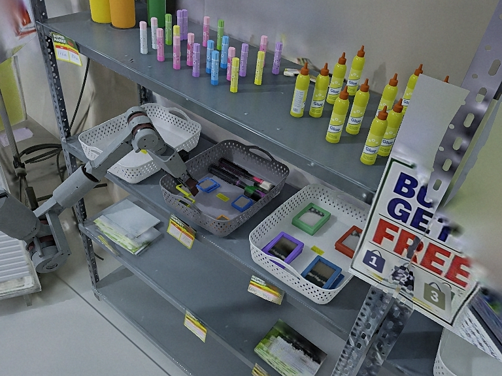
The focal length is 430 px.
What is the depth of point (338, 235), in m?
1.198
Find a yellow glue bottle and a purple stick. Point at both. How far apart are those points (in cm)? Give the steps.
Yellow glue bottle: pixel (341, 71), depth ≈ 92.8 cm
Purple stick: pixel (195, 53), depth ≈ 97.8 cm
Difference in the image plane ≈ 32.7 cm
Depth difference = 97.8 − 92.8 = 5.0 cm
Distance = √(difference in the image plane² + depth difference²) = √(32.7² + 5.0²) = 33.1 cm
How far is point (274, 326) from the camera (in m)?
1.380
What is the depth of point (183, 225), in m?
1.182
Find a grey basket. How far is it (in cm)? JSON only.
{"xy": [204, 215], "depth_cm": 110.4}
